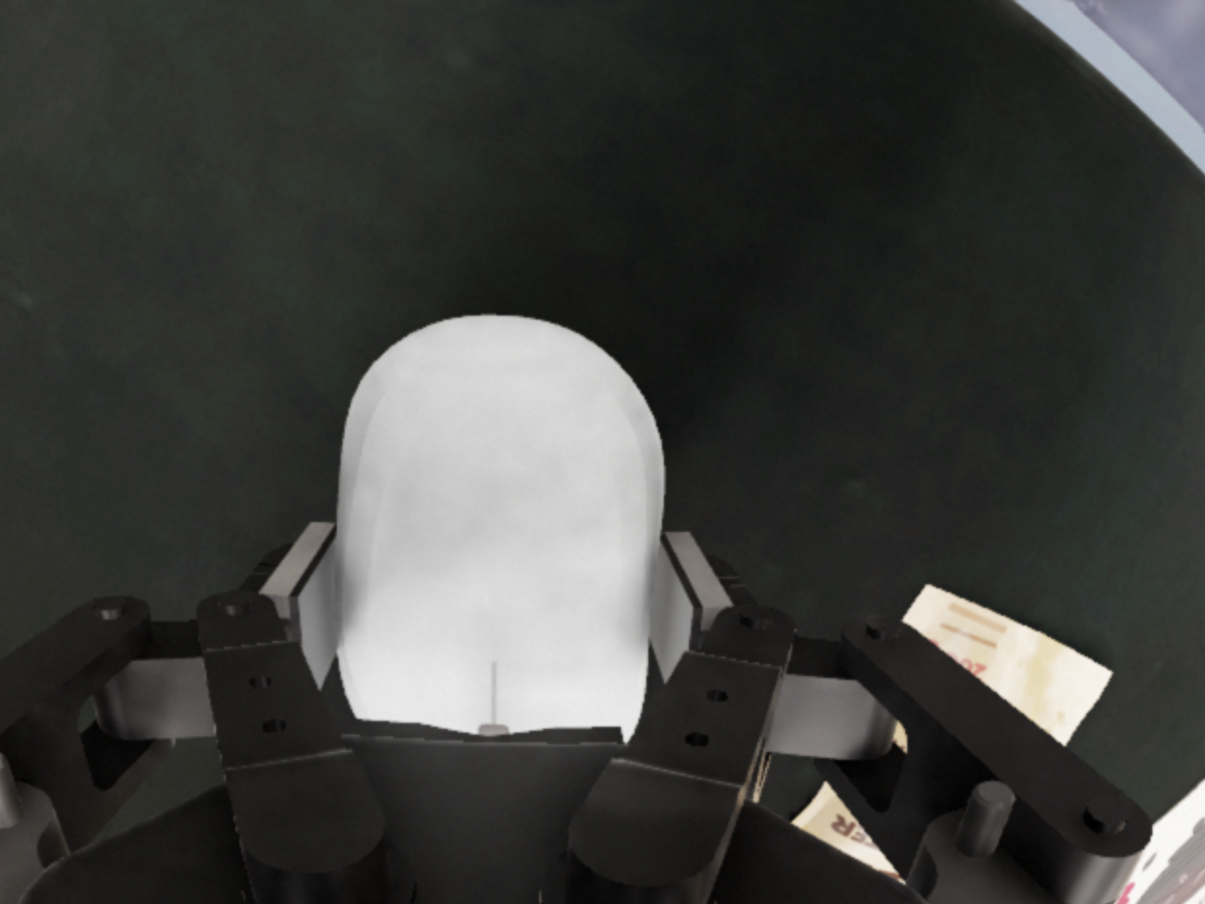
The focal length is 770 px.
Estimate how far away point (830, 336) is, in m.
0.215
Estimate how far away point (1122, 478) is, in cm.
22.5
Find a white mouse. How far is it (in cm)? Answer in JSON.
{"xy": [540, 458], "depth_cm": 12.0}
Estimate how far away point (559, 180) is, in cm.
20.8
